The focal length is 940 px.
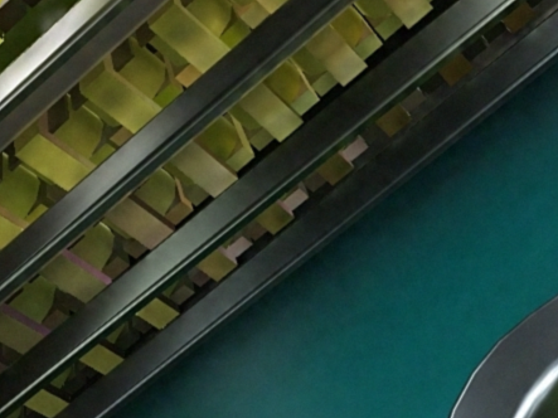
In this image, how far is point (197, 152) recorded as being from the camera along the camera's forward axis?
8.63 inches

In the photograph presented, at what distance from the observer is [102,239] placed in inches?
9.33

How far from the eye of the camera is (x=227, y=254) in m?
0.26

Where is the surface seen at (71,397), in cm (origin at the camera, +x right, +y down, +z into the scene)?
(-6.2, 5.5, 28.7)

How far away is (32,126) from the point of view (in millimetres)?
207

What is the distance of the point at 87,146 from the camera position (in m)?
0.21

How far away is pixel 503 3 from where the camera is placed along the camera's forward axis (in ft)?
0.60

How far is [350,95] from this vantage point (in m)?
0.20

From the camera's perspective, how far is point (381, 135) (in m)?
0.25

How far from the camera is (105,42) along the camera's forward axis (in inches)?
7.11
